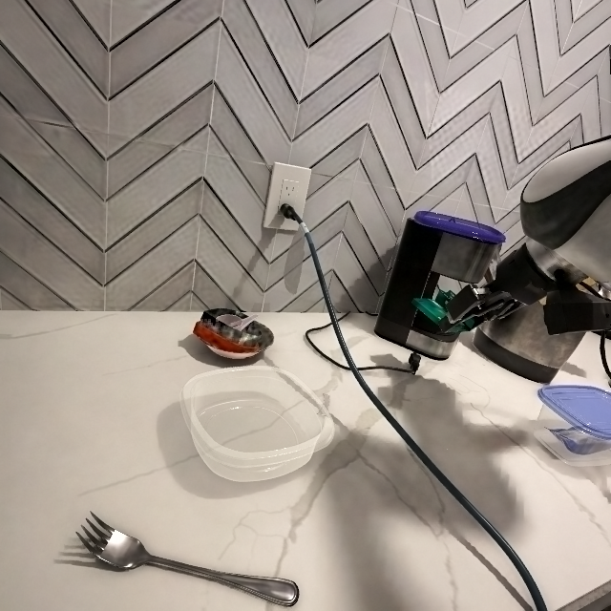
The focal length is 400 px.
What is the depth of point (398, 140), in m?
0.816
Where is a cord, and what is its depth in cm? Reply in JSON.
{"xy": [513, 557], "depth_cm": 38.3}
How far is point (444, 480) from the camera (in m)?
0.442
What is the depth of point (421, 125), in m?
0.822
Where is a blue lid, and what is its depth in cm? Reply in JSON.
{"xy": [592, 416], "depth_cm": 57.8}
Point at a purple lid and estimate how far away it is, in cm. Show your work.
Position in the image: (495, 237)
Endpoints: (414, 214), (505, 237)
Apparent size = √((505 - 414)² + (237 - 214)²) = 94 px
Actual size ≈ 17.0 cm
Depth = focal length × actual size / apparent size = 400 × 17.0 / 94 = 72.3 cm
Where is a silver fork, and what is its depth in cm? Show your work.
Position in the image: (120, 551)
Endpoints: (85, 532), (293, 604)
Apparent size = √((293 - 85)² + (604 - 532)²) = 220 px
Actual size ≈ 18.0 cm
Depth = focal length × actual size / apparent size = 400 × 18.0 / 220 = 32.7 cm
